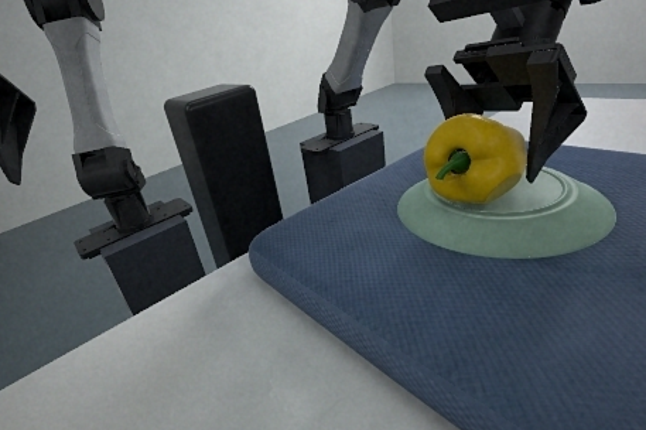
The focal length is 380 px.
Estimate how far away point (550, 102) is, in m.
0.328
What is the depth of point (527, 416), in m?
0.216
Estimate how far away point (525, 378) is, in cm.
23.1
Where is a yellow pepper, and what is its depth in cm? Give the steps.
Pixel: (460, 153)
Edge pixels: (475, 114), (475, 203)
Span in the image = 203 - 114 = 89 px
Physical span ≈ 8.1 cm
Distance from the camera = focal length * physical span / span in the image = 380 * 8.1 / 89 = 34.6 cm
